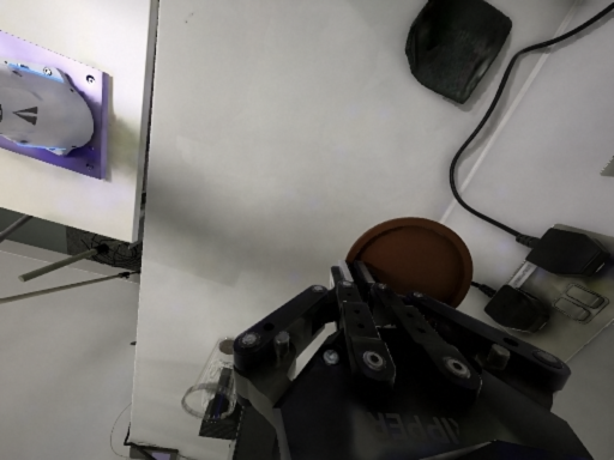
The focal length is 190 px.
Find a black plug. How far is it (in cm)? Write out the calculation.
Position in the image: (535, 314)
Edge pixels: (506, 326), (519, 288)
Size in pixels = √((519 − 506)² + (326 − 288)²) = 40 px
Actual size ≈ 5.0 cm
Depth = focal length × actual size / size in pixels = 190 × 5.0 / 40 = 23.8 cm
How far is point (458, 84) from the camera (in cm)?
30.7
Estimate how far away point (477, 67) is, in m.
0.296
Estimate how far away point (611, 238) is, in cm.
19.7
